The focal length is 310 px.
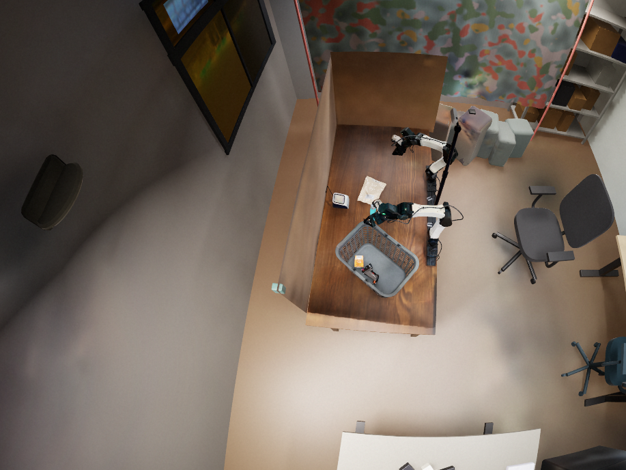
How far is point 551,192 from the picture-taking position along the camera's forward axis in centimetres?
195.1

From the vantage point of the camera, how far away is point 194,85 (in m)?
1.636

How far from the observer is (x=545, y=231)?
204.6 cm

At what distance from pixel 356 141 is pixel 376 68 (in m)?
0.665

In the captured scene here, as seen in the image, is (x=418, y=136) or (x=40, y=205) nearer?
(x=40, y=205)

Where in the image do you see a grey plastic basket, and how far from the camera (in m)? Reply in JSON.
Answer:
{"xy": [388, 285], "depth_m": 1.857}

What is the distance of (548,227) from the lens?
2.053m

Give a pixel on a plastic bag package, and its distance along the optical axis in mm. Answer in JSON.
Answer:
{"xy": [366, 195], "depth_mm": 2166}

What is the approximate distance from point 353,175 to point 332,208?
317 millimetres

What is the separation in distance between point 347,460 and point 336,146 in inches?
89.53

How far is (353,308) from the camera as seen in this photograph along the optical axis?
1862 millimetres

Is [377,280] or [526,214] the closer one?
[377,280]

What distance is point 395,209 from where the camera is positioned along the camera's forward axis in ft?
5.099

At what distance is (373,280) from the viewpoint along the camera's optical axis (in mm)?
1874

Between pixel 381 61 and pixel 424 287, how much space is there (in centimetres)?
152.9

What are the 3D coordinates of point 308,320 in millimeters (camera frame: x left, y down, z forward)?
(32, 540, 1880)

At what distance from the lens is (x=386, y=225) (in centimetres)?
205.4

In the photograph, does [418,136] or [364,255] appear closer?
[418,136]

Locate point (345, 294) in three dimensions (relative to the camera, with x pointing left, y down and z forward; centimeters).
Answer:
(-20.3, 37.5, 191.1)
